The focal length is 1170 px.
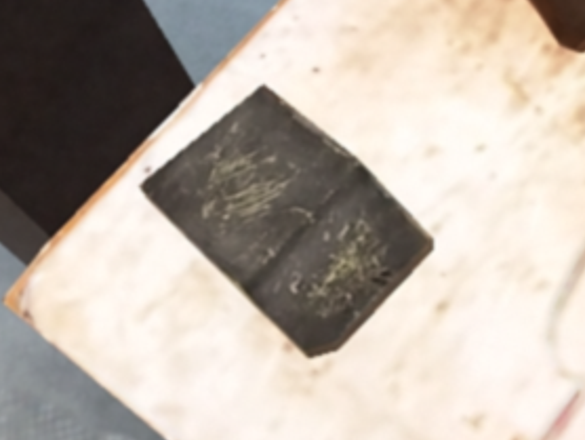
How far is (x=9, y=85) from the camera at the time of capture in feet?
2.14

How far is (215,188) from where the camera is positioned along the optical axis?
0.48m

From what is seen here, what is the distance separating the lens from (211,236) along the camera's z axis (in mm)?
470

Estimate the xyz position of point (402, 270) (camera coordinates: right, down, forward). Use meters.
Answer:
(0.042, 0.019, 0.445)

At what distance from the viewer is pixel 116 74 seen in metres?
0.72

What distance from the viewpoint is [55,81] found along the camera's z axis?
0.68 metres

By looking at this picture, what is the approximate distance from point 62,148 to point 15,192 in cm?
3.9

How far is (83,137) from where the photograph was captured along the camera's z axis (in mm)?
725

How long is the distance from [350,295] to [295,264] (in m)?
0.03

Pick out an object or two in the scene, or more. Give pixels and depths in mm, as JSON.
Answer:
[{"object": "dark brown handled awl", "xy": [567, 20], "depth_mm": 462}, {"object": "dark grey sharpening stone", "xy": [234, 175], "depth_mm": 479}]

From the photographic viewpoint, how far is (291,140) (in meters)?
0.48

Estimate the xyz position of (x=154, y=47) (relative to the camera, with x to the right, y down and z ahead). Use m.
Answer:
(-0.085, -0.108, 0.745)

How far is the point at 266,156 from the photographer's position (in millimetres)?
480
